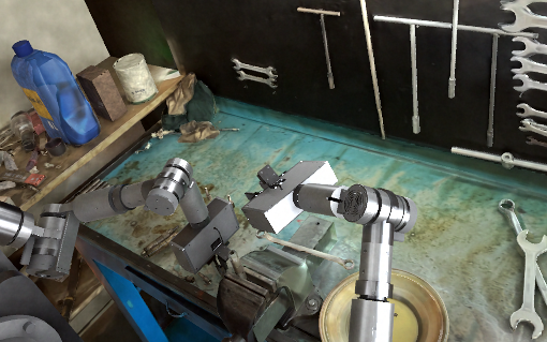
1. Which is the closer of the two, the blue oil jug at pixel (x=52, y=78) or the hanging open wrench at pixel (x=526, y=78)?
hanging open wrench
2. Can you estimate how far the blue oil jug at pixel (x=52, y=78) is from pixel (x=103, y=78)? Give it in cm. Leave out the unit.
15.3
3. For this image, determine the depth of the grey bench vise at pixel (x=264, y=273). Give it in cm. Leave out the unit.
93.1
